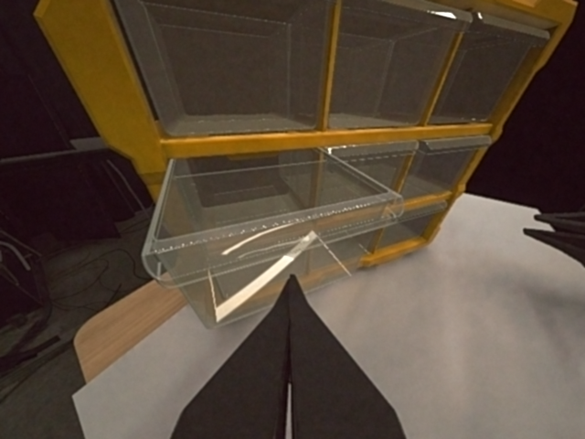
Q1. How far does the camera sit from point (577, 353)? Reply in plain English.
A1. The camera sees point (577, 353) at a depth of 8.1 in.

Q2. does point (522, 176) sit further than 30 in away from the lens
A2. Yes

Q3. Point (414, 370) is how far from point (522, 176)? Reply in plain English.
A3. The segment joining point (522, 176) and point (414, 370) has a length of 68.4 in.

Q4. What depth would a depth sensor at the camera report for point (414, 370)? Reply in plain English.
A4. Relative to the camera, point (414, 370) sits at a depth of 7.4 in.

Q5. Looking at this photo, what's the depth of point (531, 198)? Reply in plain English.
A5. Measured from the camera, point (531, 198) is 46.0 in away.

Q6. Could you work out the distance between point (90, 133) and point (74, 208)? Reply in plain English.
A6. Straight-line distance, point (90, 133) to point (74, 208): 21.6 in.

